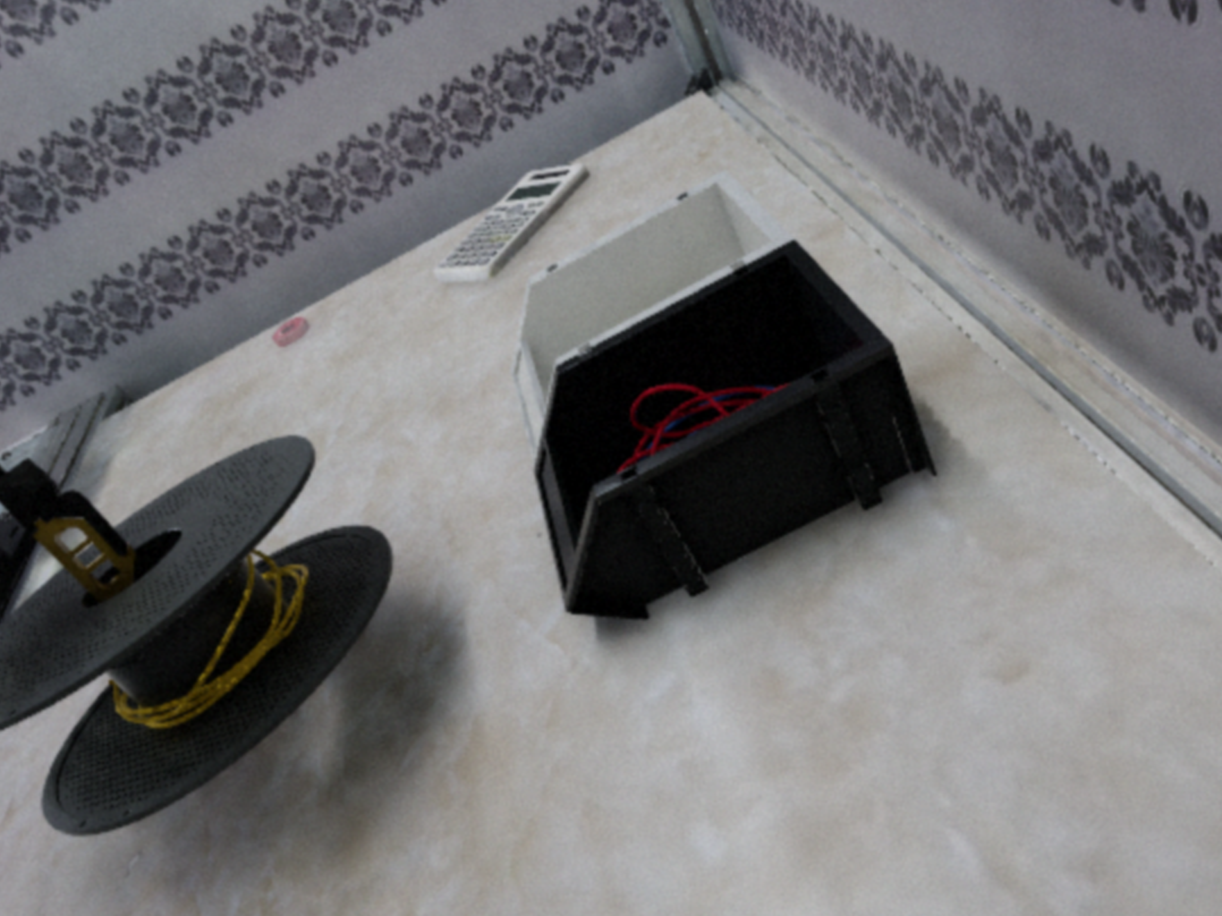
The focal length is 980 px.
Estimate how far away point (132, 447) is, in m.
0.918
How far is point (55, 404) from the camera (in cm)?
107.9
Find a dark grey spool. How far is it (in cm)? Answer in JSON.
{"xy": [243, 506], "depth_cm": 44.9}
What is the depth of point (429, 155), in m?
1.009
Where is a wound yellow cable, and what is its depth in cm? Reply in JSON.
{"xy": [248, 665], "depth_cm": 45.2}
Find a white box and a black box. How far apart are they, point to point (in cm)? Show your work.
White box: at (570, 307), depth ~ 61.5 cm
Black box: at (681, 538), depth ~ 44.9 cm
Gap in the image plane ~ 14.9 cm
Depth gap = 61.5 - 44.9 = 16.6 cm
Distance = sqrt(gap in the image plane**2 + depth gap**2) = sqrt(14.9**2 + 16.6**2) = 22.3 cm
